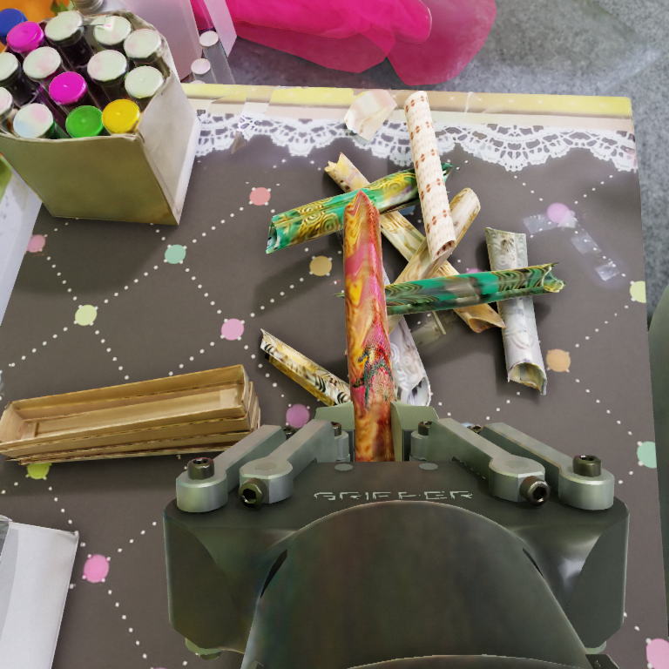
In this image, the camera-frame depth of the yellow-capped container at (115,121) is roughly 31 centimetres.
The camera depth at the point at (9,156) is 34 centimetres.
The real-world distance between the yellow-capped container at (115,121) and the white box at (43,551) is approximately 22 centimetres.
